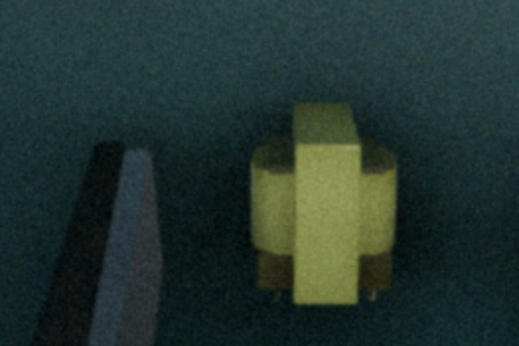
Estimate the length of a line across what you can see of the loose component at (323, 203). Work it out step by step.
Physical size ≈ 1.9 cm
Opposite edges: (251, 203), (396, 203)
Size in pixels = 396 - 251 = 145 px
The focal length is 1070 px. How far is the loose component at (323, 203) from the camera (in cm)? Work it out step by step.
Distance from the camera = focal length × physical size / size in pixels = 1070 × 1.9 / 145 = 14.0 cm
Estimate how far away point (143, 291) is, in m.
0.126
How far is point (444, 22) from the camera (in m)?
0.152
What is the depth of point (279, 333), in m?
0.161
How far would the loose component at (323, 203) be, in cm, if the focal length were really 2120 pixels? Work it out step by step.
Distance from the camera = focal length × physical size / size in pixels = 2120 × 1.9 / 145 = 27.8 cm
